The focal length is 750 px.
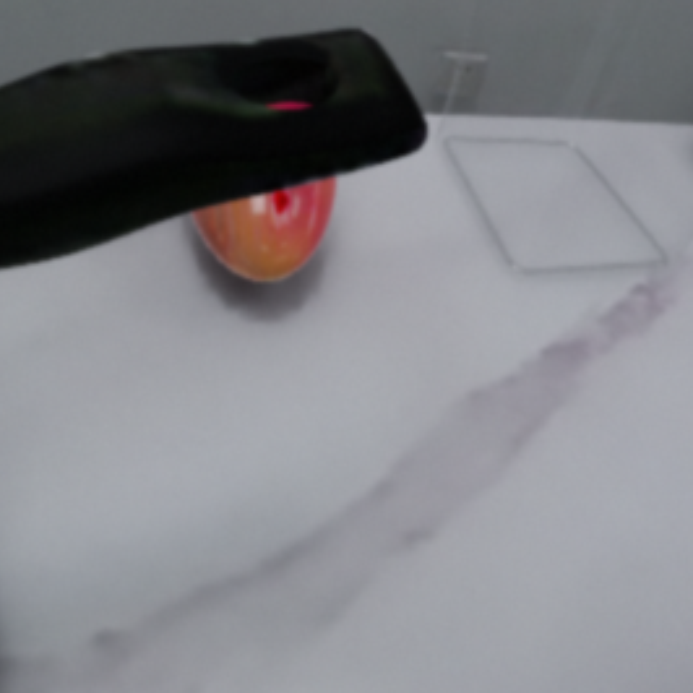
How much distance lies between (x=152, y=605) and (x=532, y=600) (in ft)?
0.41

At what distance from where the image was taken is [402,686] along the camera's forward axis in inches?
8.54

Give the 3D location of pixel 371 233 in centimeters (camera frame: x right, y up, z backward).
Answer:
(1.2, 5.3, -34.6)

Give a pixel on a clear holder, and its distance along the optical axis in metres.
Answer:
[621, 63], 0.250 metres

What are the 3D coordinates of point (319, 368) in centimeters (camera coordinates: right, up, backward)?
(-1.0, -0.9, -29.0)

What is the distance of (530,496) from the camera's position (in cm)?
27.0

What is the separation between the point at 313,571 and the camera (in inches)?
9.32

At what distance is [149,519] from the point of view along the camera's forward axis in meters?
0.24

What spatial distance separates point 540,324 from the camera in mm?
329

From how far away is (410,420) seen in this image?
0.28 m

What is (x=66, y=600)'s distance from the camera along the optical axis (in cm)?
21.2

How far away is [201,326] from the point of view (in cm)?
29.1

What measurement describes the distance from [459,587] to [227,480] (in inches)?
3.37
